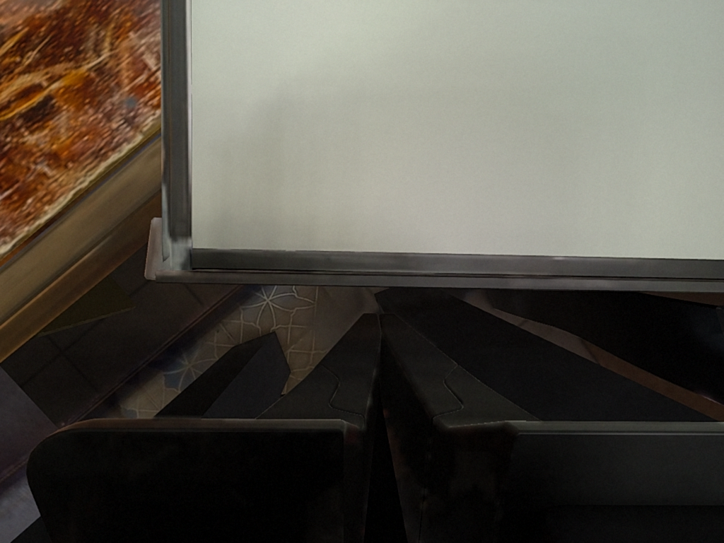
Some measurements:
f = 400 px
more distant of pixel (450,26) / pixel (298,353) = pixel (298,353)
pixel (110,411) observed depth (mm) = 1260
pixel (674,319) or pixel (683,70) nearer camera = pixel (683,70)
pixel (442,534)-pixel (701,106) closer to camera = pixel (442,534)
